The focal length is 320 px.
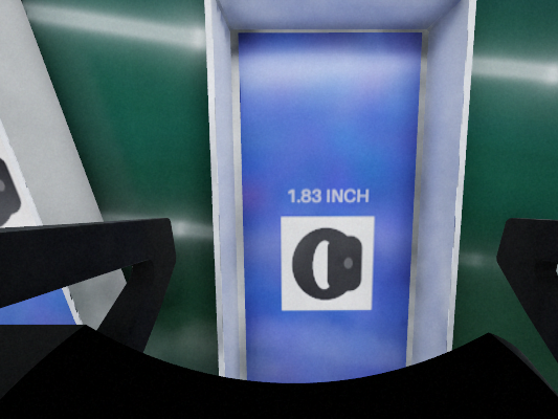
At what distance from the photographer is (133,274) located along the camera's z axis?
84 millimetres

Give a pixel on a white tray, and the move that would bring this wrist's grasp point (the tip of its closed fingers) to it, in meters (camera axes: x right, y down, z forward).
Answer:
(430, 240), offset (0.032, 0.001, 0.008)

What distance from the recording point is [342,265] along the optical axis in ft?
0.38

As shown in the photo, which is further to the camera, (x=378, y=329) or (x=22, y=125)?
(x=378, y=329)

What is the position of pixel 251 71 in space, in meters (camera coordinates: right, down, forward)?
(-0.009, -0.045, 0.107)

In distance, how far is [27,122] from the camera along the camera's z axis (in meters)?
0.10

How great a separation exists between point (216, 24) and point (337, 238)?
0.07 meters

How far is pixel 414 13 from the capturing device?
93mm

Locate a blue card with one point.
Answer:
(309, 136)

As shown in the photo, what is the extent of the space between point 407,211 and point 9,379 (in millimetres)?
113

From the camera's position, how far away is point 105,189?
119mm

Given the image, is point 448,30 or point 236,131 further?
point 236,131

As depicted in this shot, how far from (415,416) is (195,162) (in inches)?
4.32

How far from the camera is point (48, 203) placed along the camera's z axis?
97mm

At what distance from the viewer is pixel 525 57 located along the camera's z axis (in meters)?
0.11

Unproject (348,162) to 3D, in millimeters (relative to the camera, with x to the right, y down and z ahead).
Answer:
(24, -16, 110)

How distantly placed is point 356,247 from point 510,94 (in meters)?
0.07

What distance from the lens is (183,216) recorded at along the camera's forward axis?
119 mm
